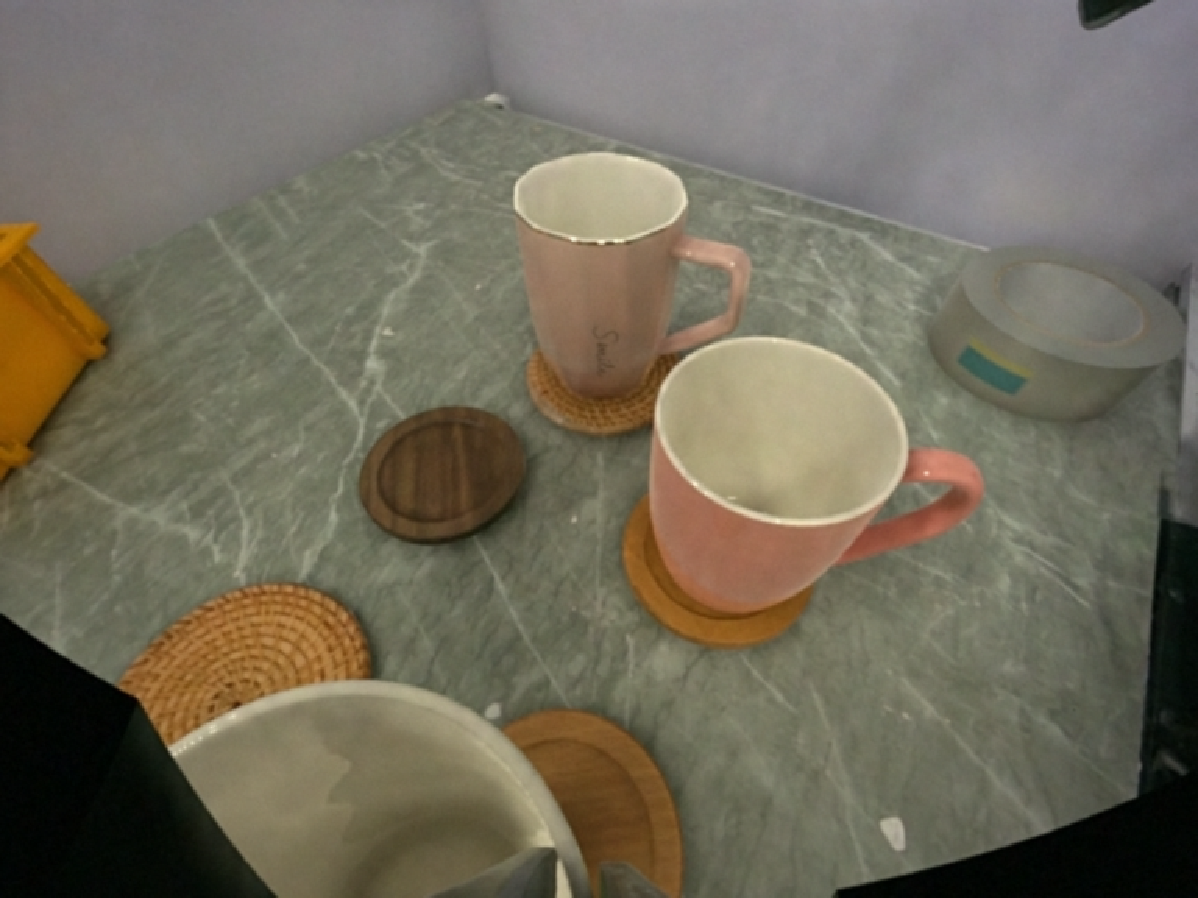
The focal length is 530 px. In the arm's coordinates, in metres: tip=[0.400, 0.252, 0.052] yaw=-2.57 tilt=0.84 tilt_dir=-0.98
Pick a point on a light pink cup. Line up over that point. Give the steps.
Light pink cup: pixel (609, 250)
Where the gripper would land: (595, 849)
Gap right in the picture: about 0.007 m
Gap up in the picture: about 0.207 m
Picture right, in the arm's axes = (cos(yaw), sin(yaw)) = (cos(-2.57), sin(-2.57)) = (-0.841, -0.541)
Picture up, in the arm's axes = (-sin(yaw), cos(yaw)) = (0.541, -0.841)
Move = gap right * picture right + gap up * picture up = 0.007 * (-0.841, -0.541) + 0.207 * (0.541, -0.841) = (0.106, -0.178) m
Target = tip + move = (0.400, 0.252) + (0.106, -0.178) = (0.506, 0.074) m
Distance to move = sqrt(0.106^2 + (-0.178)^2) = 0.207 m
Lined up already (within 0.02 m)? 0.207 >= 0.02, so no
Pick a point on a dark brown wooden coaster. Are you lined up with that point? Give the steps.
Dark brown wooden coaster: pixel (448, 488)
Where the gripper would land: (595, 849)
Gap right in the picture: about -0.081 m
Gap up in the picture: about 0.155 m
Picture right, in the arm's axes = (cos(yaw), sin(yaw)) = (cos(-2.57), sin(-2.57)) = (-0.841, -0.541)
Picture up, in the arm's axes = (-sin(yaw), cos(yaw)) = (0.541, -0.841)
Move = gap right * picture right + gap up * picture up = -0.081 * (-0.841, -0.541) + 0.155 * (0.541, -0.841) = (0.152, -0.087) m
Target = tip + move = (0.400, 0.252) + (0.152, -0.087) = (0.552, 0.165) m
Distance to move = sqrt(0.152^2 + (-0.087)^2) = 0.175 m
Lined up (within 0.02 m)? 0.175 >= 0.02, so no
